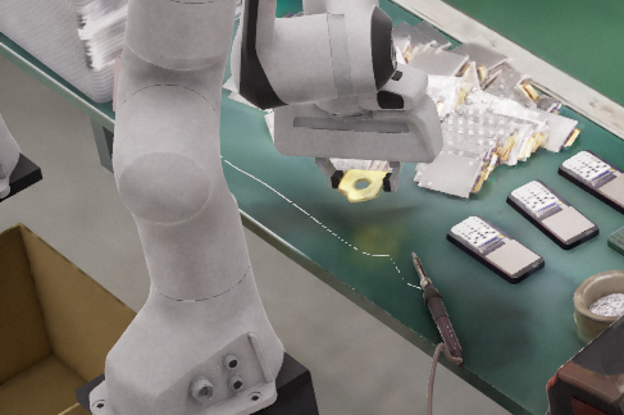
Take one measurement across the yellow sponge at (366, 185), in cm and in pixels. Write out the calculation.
Physical size ≈ 5.5 cm
Edges: (338, 184), (382, 187)
Size in pixels = √((382 - 338)² + (187 - 184)²) = 44 px
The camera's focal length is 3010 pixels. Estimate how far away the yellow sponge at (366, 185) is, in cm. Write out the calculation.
Distance from the camera = focal length × physical size / size in pixels = 3010 × 5.5 / 44 = 376.2 cm
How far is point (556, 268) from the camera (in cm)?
345.7
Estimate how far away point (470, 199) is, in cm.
358.3
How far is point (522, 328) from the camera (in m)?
3.378
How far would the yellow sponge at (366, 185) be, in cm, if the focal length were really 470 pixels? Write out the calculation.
Distance from the camera = focal length × physical size / size in pixels = 470 × 5.5 / 44 = 58.8 cm
